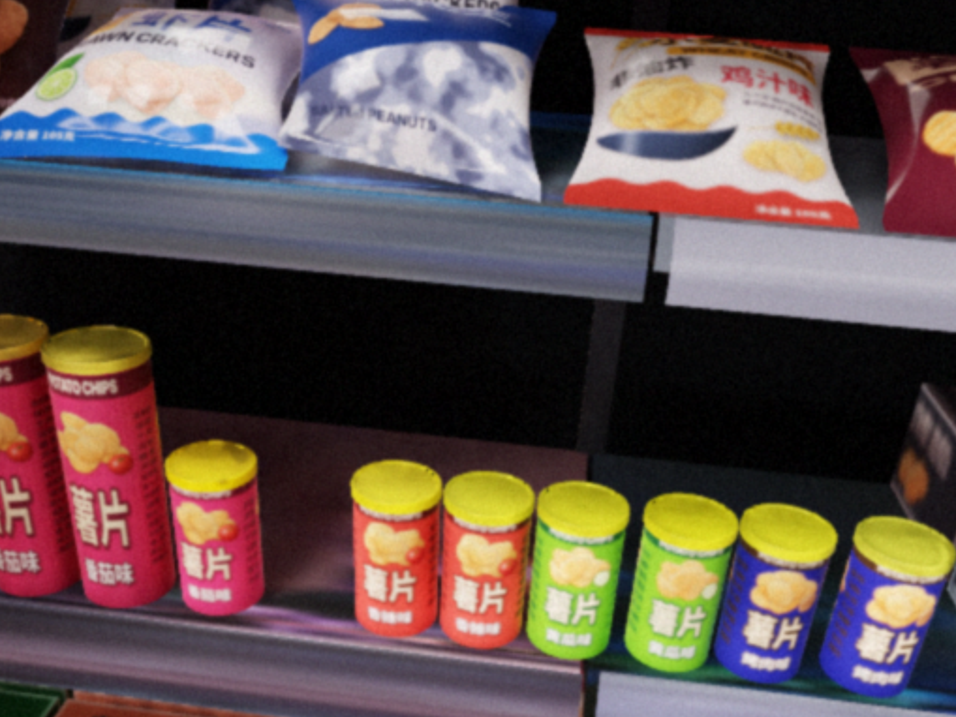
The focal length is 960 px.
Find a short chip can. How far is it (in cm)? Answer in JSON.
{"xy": [784, 610], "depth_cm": 68.1}
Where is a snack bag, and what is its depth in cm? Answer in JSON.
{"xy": [703, 94], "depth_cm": 57.0}
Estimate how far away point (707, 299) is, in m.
0.543
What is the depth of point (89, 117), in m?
0.571
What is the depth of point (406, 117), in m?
0.559
